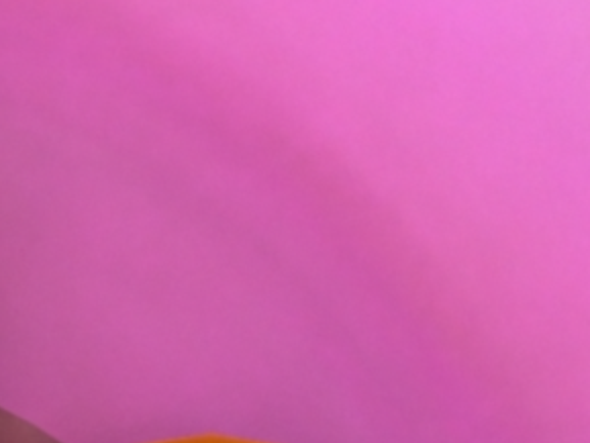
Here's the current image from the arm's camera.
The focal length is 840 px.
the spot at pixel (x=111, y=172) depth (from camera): 12.5 cm
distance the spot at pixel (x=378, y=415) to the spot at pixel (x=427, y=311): 1.8 cm
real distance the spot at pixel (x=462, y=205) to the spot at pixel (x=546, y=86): 2.2 cm
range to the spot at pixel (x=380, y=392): 13.8 cm
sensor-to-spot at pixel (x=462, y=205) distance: 12.8 cm
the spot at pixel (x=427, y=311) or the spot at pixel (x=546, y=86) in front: the spot at pixel (x=546, y=86)
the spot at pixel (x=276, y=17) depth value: 11.8 cm
